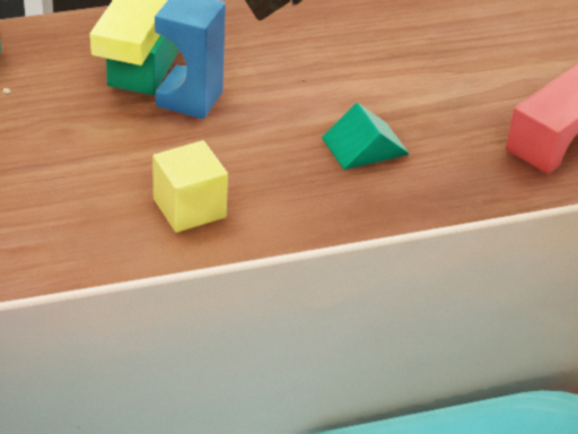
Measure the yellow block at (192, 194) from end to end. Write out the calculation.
Real span ≈ 4.0 cm
Edges: (179, 146), (201, 224)
Span in pixels = √((201 − 179)² + (224 − 146)²) = 81 px
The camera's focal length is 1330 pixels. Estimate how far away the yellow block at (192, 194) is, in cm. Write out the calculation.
Depth = focal length × real span ÷ span in pixels = 1330 × 4.0 ÷ 81 = 65.7 cm
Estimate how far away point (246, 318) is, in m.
0.45
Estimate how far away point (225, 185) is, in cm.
65.6
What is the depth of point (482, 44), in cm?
80.1
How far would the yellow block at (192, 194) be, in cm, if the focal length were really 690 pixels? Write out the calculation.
Depth = focal length × real span ÷ span in pixels = 690 × 4.0 ÷ 81 = 34.1 cm
